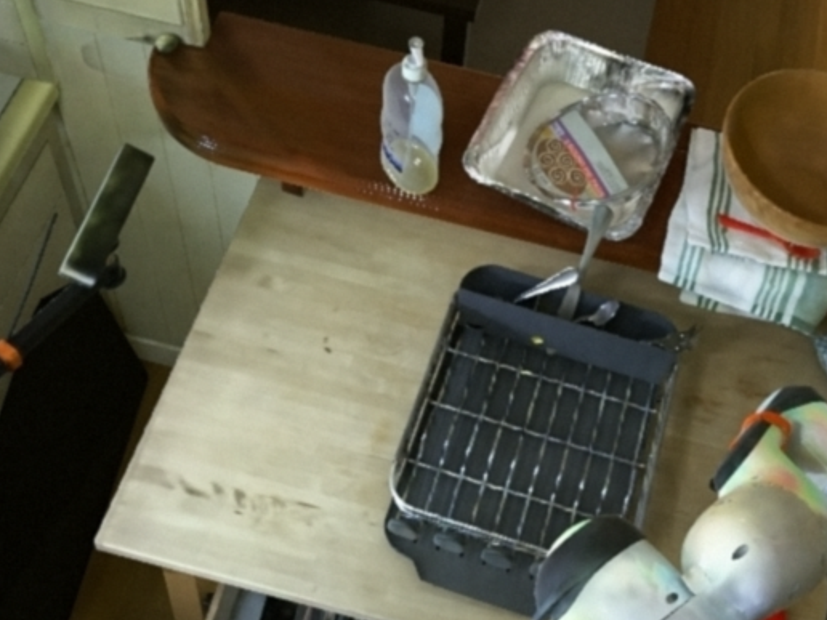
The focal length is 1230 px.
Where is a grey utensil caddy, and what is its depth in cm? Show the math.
Pixel: (534, 318)
Opposite edges: (458, 288), (677, 354)
Apparent size = √((677 − 458)² + (354 − 288)²) = 229 px
Real size ≈ 30.2 cm
Distance from the camera = focal length × real size ÷ apparent size = 1230 × 30.2 ÷ 229 = 162.2 cm
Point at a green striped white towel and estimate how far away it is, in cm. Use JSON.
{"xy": [792, 290], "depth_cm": 168.7}
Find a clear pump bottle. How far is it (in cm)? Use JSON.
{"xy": [409, 103], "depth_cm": 157.0}
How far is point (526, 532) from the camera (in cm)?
158.6
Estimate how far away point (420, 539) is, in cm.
156.9
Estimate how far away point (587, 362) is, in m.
1.705
